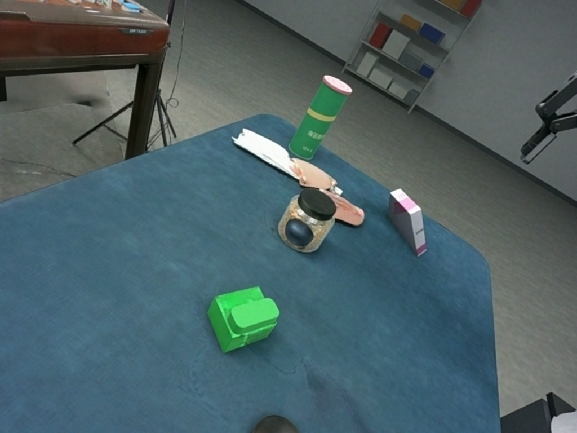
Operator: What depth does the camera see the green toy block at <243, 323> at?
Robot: 37.4 centimeters
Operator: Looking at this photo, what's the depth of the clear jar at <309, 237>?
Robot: 55.4 centimeters
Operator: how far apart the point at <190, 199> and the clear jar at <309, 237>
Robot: 20.7 centimeters
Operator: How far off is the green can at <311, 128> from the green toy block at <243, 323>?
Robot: 53.8 centimeters
